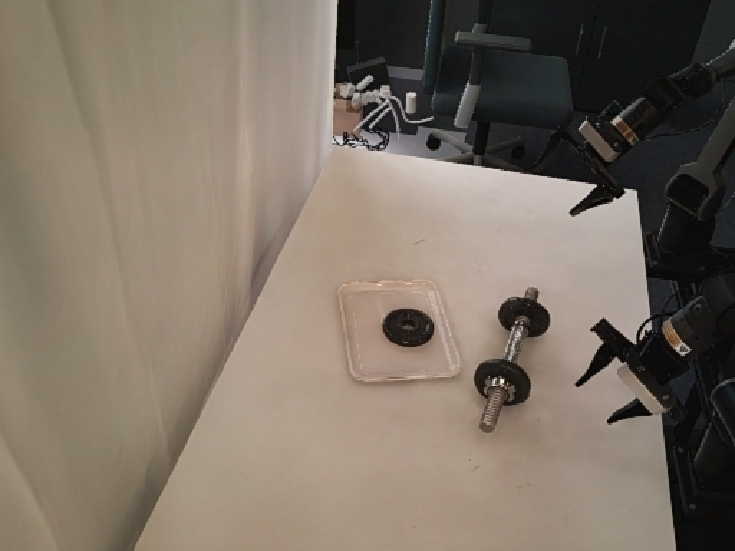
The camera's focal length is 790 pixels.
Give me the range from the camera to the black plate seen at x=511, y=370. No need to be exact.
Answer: 1.3 metres.
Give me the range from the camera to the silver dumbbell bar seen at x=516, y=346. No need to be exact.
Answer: 1.3 metres.
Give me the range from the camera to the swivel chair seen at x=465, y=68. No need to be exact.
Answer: 3.0 metres.
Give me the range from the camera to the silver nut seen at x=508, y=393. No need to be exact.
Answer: 1.3 metres.
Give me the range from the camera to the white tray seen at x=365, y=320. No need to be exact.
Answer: 1.5 metres.
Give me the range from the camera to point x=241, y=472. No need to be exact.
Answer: 1.2 metres.
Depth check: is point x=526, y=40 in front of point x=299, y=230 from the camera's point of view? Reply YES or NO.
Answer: NO.
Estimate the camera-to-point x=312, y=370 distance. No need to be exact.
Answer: 1.4 metres.
